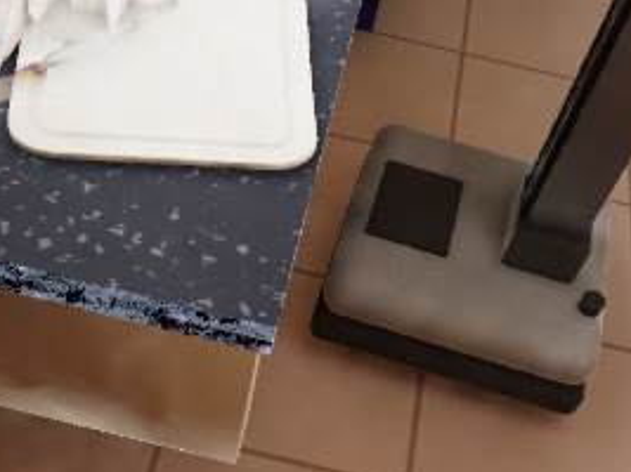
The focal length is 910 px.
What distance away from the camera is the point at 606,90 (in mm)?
1344

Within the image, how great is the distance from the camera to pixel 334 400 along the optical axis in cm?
157.5

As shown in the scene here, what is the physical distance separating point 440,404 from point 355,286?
11.19 inches

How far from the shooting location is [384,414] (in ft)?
5.156

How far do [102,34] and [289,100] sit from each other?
14.9 cm

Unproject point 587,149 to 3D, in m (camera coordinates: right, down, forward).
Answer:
(0.411, -0.127, 1.420)

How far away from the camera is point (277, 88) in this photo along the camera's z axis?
0.679 meters

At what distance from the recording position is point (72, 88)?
0.643 m

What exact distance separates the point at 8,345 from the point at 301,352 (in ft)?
1.752

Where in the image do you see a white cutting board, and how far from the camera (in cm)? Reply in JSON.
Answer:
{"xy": [242, 29], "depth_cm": 72.1}

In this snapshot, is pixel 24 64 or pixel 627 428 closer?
pixel 24 64

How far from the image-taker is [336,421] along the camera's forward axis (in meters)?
1.545

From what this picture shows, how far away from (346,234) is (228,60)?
0.924m

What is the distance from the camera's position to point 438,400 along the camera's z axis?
1.611 m

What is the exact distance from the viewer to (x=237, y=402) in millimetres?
1324

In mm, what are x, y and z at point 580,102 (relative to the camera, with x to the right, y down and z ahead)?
(386, -191, 1378)
